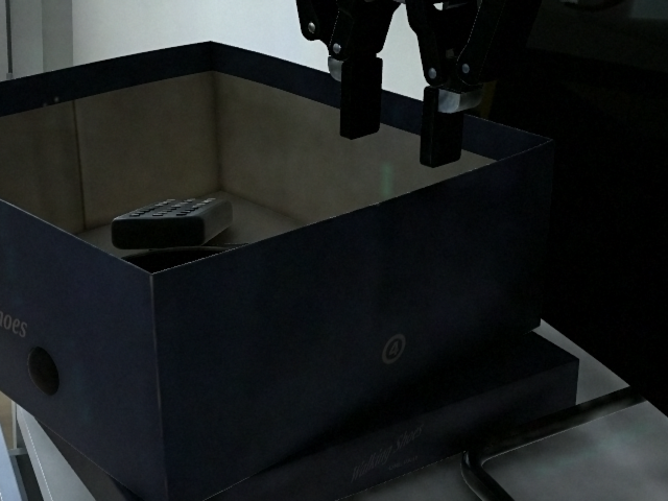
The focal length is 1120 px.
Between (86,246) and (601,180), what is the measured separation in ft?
0.97

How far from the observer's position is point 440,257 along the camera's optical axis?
0.56 meters

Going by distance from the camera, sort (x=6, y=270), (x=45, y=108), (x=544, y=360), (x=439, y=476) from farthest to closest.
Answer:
(x=45, y=108), (x=544, y=360), (x=439, y=476), (x=6, y=270)

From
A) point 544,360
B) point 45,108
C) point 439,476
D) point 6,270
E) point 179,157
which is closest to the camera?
point 6,270

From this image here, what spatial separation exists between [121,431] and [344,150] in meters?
0.30

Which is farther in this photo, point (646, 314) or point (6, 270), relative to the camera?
point (646, 314)

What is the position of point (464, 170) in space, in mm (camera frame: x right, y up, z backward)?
(78, 48, -664)

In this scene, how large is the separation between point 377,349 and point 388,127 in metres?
0.20

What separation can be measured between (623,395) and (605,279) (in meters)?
0.07

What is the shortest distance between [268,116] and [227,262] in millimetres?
339

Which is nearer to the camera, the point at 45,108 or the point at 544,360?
the point at 544,360

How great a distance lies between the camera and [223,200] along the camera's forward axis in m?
0.77

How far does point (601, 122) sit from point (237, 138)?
0.30 m

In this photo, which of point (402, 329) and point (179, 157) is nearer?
point (402, 329)

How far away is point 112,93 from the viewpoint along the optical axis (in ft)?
2.52

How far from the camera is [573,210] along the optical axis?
0.65 meters

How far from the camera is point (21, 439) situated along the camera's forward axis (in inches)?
40.99

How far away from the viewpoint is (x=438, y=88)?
49.2 centimetres

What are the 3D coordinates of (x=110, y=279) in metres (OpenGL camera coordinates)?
(-0.094, -0.012, -0.469)

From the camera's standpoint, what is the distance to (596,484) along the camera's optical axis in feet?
1.92

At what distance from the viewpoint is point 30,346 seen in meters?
0.54

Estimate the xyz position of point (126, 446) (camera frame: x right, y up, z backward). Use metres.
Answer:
(-0.092, -0.087, -0.499)

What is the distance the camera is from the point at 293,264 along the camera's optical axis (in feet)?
1.63
